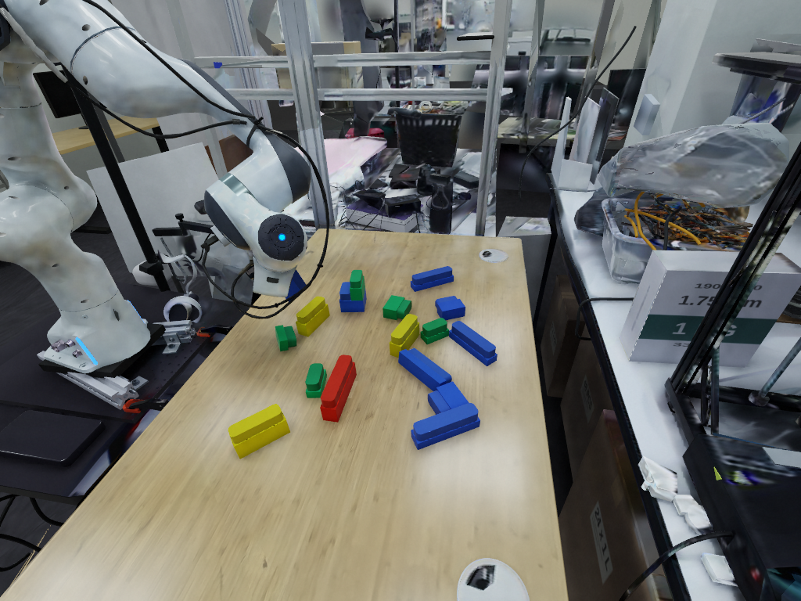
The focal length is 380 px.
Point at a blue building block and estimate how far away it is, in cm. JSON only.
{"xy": [460, 422], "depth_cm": 68.3}
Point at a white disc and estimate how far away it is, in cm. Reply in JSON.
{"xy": [505, 586], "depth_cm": 50.5}
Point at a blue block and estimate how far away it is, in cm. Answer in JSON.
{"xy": [344, 304], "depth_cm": 100.6}
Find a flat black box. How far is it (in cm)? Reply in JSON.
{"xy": [30, 439], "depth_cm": 76.4}
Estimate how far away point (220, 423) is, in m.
0.74
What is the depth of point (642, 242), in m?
0.86
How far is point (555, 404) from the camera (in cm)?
167.0
